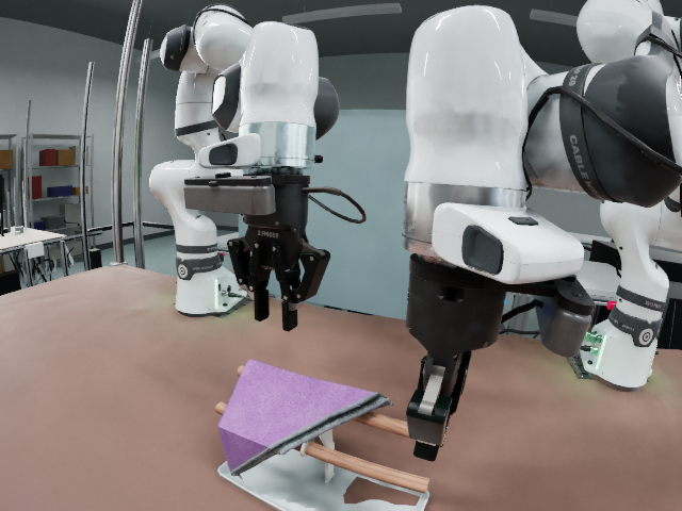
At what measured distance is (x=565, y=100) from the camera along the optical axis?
0.171m

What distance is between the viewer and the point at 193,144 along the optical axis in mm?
732

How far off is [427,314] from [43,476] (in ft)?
1.653

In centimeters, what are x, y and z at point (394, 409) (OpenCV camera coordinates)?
(8.7, 24.9, 51.2)

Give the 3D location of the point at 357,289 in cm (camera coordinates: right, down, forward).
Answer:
(7.6, 15.4, 156.6)

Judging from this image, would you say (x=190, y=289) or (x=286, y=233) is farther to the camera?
(x=190, y=289)

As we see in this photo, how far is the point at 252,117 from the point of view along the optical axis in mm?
329

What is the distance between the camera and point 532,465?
0.359 metres

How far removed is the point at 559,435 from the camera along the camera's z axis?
409 millimetres

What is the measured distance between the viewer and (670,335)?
111.1 centimetres

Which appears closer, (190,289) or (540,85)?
(540,85)

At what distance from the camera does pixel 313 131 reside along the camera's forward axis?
0.359 meters

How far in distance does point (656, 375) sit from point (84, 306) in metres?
1.507

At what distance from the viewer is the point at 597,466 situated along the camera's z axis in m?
0.326

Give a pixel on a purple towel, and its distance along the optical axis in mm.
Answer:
(281, 425), 299 mm

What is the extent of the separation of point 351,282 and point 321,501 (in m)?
1.262

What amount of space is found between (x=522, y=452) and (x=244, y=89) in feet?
1.947
